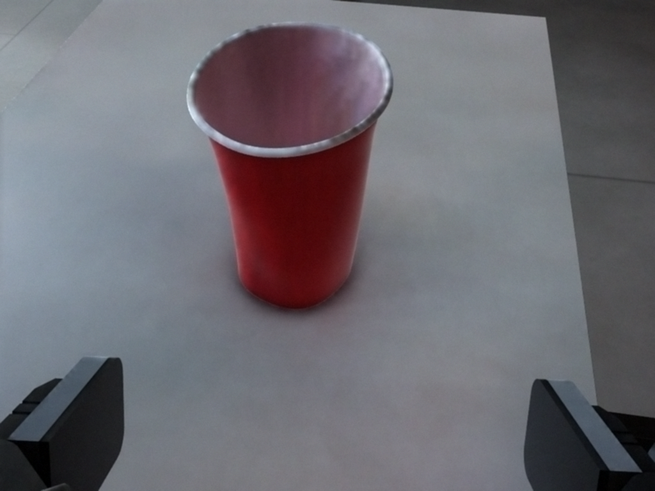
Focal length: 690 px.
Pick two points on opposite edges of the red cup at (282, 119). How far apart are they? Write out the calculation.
Physical size: about 13.9 cm
Edges: (244, 286), (305, 22)
Size in the image = sqrt((305 - 244)^2 + (286 - 22)^2) = 271 px
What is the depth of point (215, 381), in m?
0.336
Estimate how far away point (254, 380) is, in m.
0.336
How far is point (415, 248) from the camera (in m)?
0.404
